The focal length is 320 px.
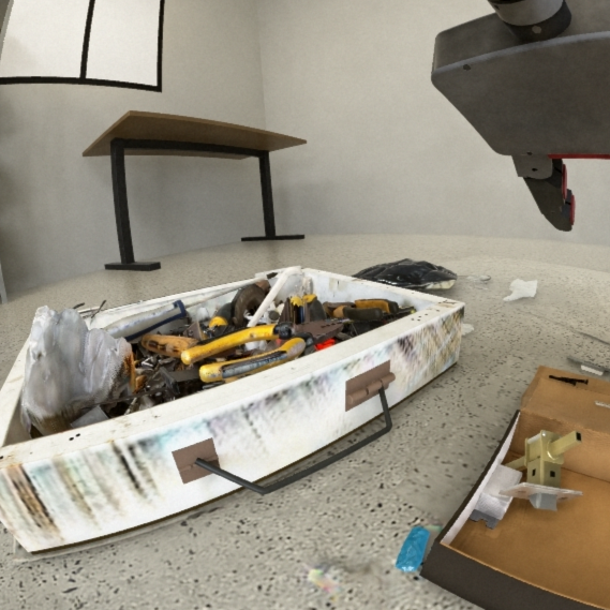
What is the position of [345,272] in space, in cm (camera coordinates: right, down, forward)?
(12.9, -10.1, 100.5)

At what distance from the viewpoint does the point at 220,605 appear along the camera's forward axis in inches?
4.63

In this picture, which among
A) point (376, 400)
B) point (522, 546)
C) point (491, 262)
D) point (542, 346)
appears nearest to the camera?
point (522, 546)

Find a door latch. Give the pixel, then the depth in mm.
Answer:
(540, 488), 132 mm

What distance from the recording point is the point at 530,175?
23.2cm

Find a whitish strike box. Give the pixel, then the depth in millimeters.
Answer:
[499, 504], 151 millimeters

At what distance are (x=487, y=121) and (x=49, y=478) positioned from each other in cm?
37.3

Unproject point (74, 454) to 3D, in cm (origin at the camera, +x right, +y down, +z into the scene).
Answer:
(-12.7, 8.4, 13.2)

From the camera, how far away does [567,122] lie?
0.458 ft

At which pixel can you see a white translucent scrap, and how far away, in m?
(530, 289), 0.614 m

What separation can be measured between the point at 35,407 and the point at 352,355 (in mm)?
250

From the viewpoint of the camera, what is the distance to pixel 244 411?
19.5 cm

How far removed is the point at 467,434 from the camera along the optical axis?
246 millimetres

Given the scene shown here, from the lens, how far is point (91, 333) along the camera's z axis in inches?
8.93

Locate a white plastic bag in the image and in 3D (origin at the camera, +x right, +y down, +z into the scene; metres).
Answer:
(78, 354), at (-0.190, 0.043, 0.222)

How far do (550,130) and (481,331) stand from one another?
36.4cm

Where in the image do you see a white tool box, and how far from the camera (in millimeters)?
[143,471], 159 millimeters

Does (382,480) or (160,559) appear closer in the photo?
(160,559)

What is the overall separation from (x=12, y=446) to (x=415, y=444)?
0.300 metres

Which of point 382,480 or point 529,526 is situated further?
point 382,480

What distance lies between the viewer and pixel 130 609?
0.103 meters

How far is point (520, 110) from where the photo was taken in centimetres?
15.5
